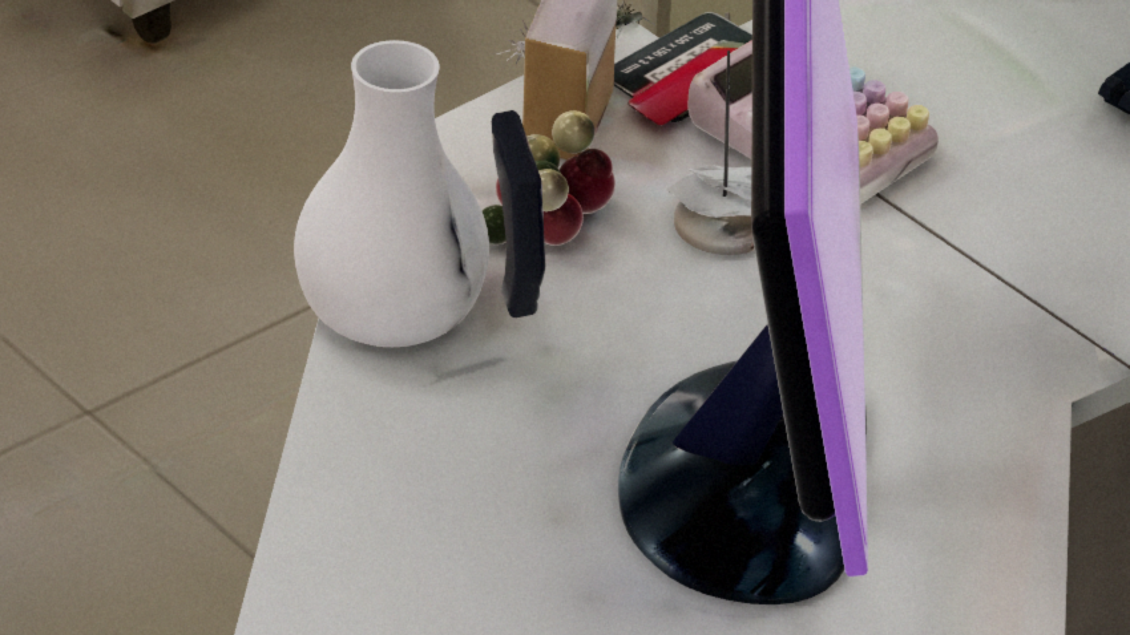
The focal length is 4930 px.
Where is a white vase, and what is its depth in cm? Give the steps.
Position in the image: (398, 237)
Opposite edges: (325, 172), (486, 226)
Span in the image = sqrt((486 - 325)**2 + (226 - 172)**2) = 170 px
Actual span ~ 11.5 cm
Depth = focal length * actual span / span in the image = 4930 * 11.5 / 170 = 333.5 cm
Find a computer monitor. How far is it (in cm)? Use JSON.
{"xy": [746, 504], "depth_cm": 319.4}
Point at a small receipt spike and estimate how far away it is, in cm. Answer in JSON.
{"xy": [727, 206], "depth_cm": 342.5}
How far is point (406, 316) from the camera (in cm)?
329.0
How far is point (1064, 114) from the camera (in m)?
3.562
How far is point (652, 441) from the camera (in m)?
3.250
